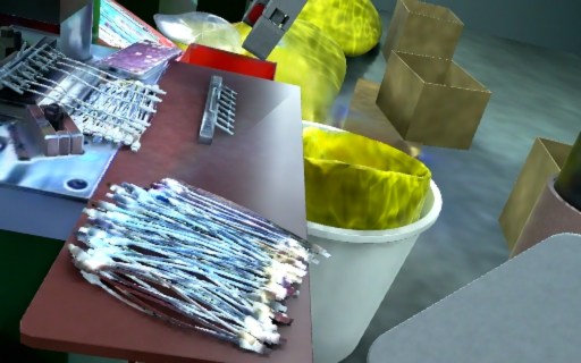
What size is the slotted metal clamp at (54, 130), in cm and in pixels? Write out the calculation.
Physical span ≈ 6.3 cm
Endpoints: (52, 103), (57, 155)
Span in the image = √((57 - 52)² + (155 - 103)²) = 52 px
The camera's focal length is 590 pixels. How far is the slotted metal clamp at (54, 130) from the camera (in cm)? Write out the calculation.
Distance from the camera = focal length × physical span / span in the image = 590 × 6.3 / 52 = 71.5 cm
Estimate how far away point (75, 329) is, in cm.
45.7
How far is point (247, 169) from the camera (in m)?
0.74
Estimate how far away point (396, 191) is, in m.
1.21
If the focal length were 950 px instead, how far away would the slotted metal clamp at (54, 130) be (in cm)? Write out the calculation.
Distance from the camera = focal length × physical span / span in the image = 950 × 6.3 / 52 = 115.1 cm
